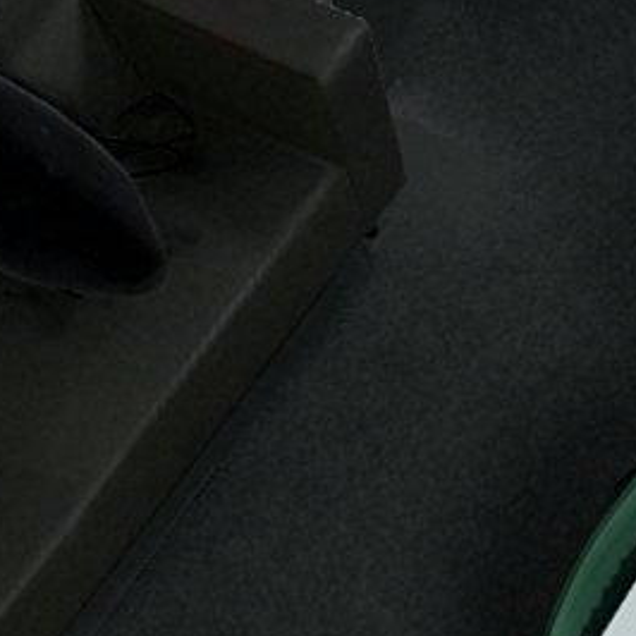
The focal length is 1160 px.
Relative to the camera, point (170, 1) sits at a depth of 2.38 metres.
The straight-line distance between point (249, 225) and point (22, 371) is 0.54 metres.
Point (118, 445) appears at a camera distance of 2.22 metres.
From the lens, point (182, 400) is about 2.29 metres away.
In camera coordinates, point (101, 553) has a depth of 2.29 metres.
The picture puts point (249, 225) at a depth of 2.39 metres.
